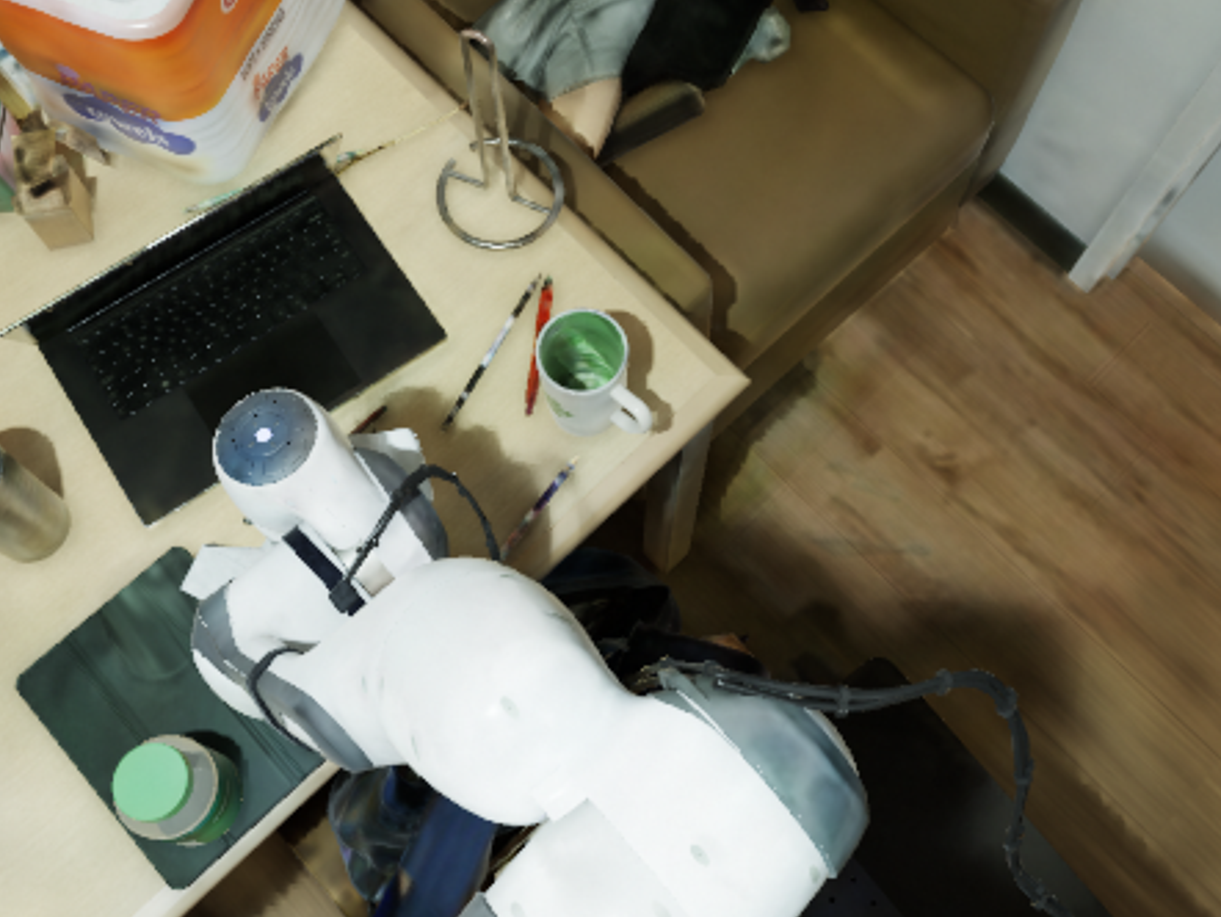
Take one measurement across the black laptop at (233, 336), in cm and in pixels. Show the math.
Actual size: about 34.4 cm
Edges: (83, 425), (386, 248)
Size in the image = sqrt((386 - 83)^2 + (425 - 248)^2) = 351 px
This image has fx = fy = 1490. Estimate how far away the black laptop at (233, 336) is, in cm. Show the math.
Distance = focal length * actual size / size in the image = 1490 * 34.4 / 351 = 146.0 cm
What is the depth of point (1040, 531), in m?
2.24
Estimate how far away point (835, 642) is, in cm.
216.8
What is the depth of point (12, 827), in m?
1.33
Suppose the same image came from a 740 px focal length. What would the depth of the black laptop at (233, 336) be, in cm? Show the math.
Distance = focal length * actual size / size in the image = 740 * 34.4 / 351 = 72.5 cm
